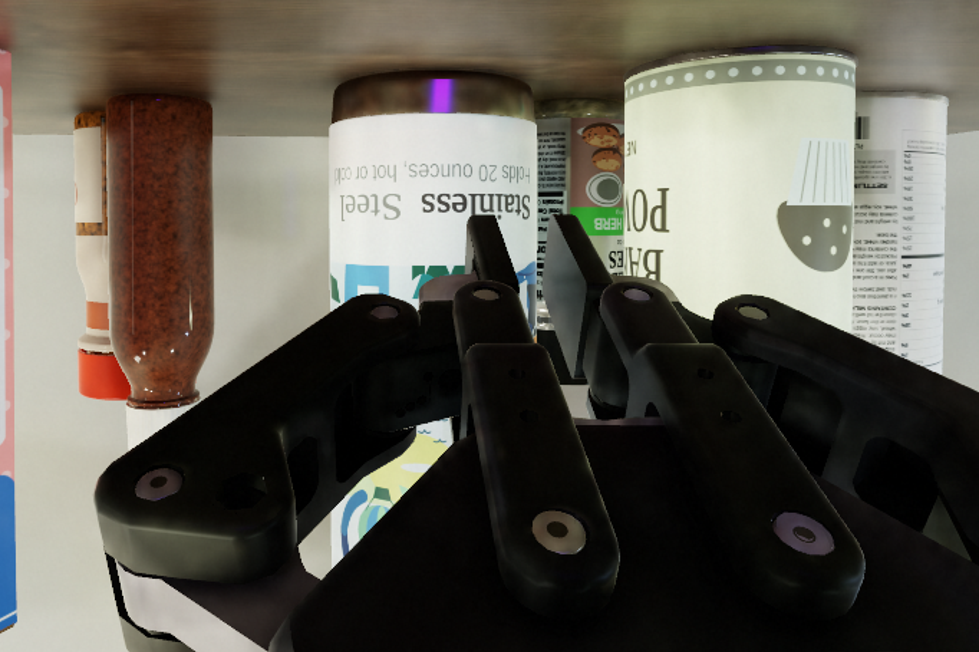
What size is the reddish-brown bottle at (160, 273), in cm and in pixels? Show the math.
Physical size ≈ 12.3 cm
Edge pixels: (159, 93), (162, 407)
Apparent size = √((162 − 159)² + (407 − 93)²) = 314 px
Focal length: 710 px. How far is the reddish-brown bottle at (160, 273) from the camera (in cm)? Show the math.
Depth = focal length × physical size ÷ apparent size = 710 × 12.3 ÷ 314 = 27.8 cm
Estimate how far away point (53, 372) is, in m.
0.518
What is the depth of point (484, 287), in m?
0.132
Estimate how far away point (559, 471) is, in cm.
8.0
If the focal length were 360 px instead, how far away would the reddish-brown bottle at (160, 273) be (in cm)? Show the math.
Depth = focal length × physical size ÷ apparent size = 360 × 12.3 ÷ 314 = 14.1 cm
